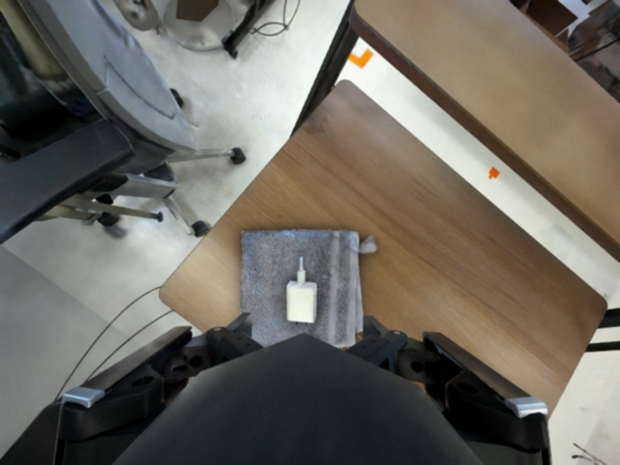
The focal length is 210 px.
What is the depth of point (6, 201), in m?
0.319
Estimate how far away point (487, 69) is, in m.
0.225
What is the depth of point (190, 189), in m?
0.983
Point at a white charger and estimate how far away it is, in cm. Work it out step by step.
Position in the image: (299, 299)
Edge pixels: (301, 256), (301, 322)
Apparent size = 322 − 256 = 66 px
True size ≈ 8.5 cm
Distance = focal length × true size ÷ apparent size = 210 × 8.5 ÷ 66 = 27.0 cm
